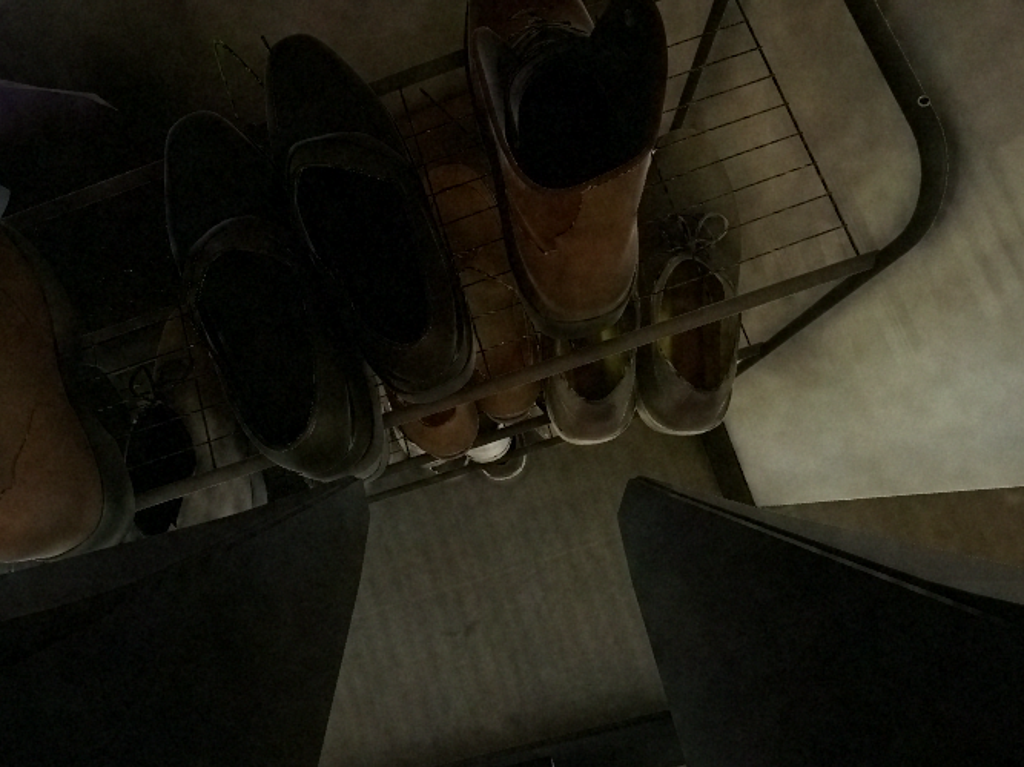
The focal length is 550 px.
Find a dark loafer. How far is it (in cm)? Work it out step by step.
Pixel: (366, 187)
Edges: (301, 241), (426, 193)
Apparent size = √((426 − 301)² + (241 − 193)²) = 134 px
Real size ≈ 9.4 cm
Depth = focal length × real size / apparent size = 550 × 9.4 / 134 = 38.6 cm
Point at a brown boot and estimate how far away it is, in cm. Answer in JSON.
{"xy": [584, 123], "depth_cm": 39.3}
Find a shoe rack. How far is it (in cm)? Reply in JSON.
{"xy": [937, 177], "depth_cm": 33.3}
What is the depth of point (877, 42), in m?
0.341
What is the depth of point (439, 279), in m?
0.345
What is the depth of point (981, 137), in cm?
31.7
